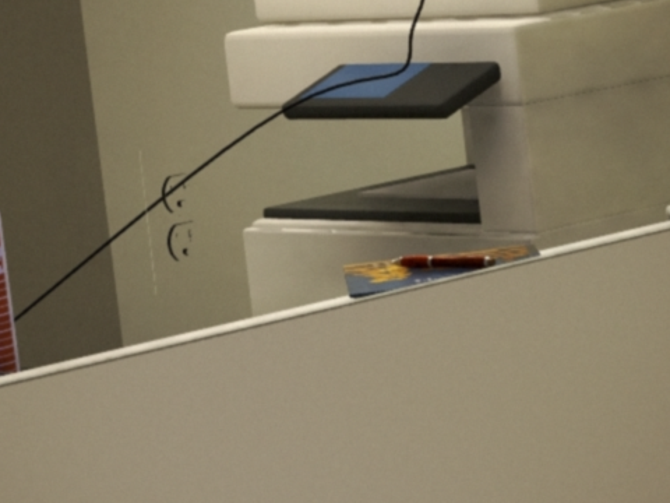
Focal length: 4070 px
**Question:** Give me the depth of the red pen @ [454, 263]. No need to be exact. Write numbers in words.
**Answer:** three hundred ninety centimetres

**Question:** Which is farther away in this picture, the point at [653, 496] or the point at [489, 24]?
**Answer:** the point at [489, 24]

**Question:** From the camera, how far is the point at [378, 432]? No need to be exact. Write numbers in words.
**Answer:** three hundred thirty-five centimetres

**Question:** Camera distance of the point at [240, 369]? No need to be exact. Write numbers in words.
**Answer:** three hundred twenty-six centimetres

